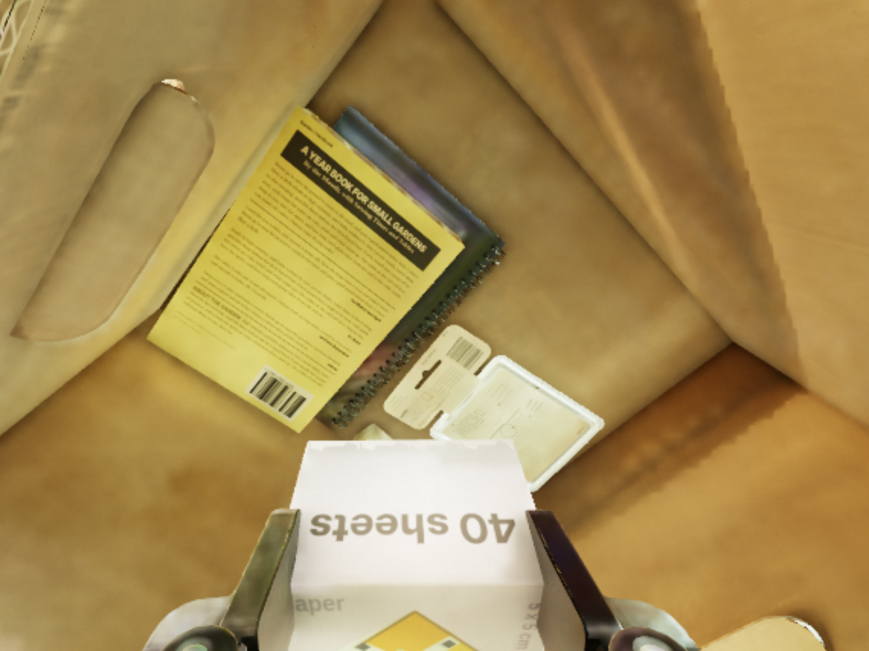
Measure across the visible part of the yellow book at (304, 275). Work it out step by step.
Physical span ≈ 13.8 cm
Endpoints: (222, 220), (389, 332)
Span in pixels = √((389 - 222)² + (332 - 220)²) = 201 px
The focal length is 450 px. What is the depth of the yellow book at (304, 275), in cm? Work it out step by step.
Depth = focal length · physical span / span in pixels = 450 · 13.8 / 201 = 30.9 cm
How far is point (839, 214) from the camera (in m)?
0.130
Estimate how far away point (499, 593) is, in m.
0.095
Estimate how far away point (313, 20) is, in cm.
20.3
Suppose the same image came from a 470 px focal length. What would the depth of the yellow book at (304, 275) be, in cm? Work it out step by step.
Depth = focal length · physical span / span in pixels = 470 · 13.8 / 201 = 32.3 cm
